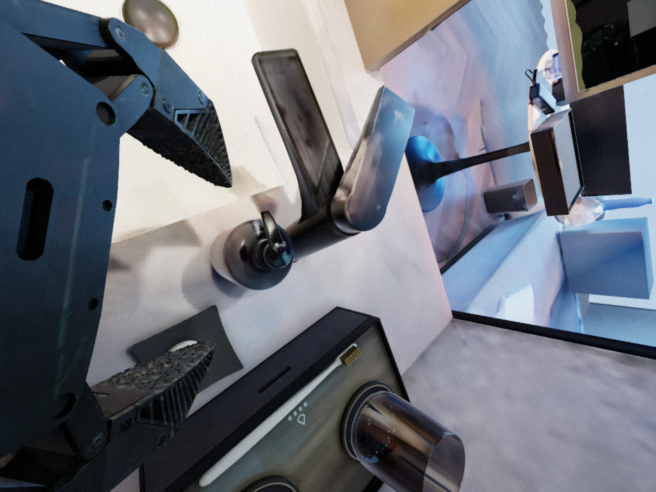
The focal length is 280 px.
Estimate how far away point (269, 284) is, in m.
0.258
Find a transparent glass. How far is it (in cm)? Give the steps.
Pixel: (416, 446)
Edges: (385, 482), (431, 417)
Span in the image = √((431 − 385)² + (482 − 417)²) = 80 px
Physical span ≈ 7.5 cm
Depth = focal length × physical span ÷ span in the image = 280 × 7.5 ÷ 80 = 26.2 cm
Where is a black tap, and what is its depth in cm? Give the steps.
Pixel: (287, 73)
Edges: (274, 50), (326, 247)
Span in the image = √((326 − 274)² + (247 − 50)²) = 204 px
Physical span ≈ 16.4 cm
Depth = focal length × physical span ÷ span in the image = 280 × 16.4 ÷ 204 = 22.5 cm
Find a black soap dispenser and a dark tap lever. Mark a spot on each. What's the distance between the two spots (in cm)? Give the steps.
Black soap dispenser: at (238, 261), depth ≈ 24.1 cm
Dark tap lever: at (382, 122), depth ≈ 21.9 cm
Difference in the image plane ≈ 16.3 cm
Depth difference = 24.1 − 21.9 = 2.2 cm
Straight-line distance = √(difference in the image plane² + depth difference²) = √(16.3² + 2.2²) = 16.4 cm
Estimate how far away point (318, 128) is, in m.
0.239
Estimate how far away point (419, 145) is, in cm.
176.7
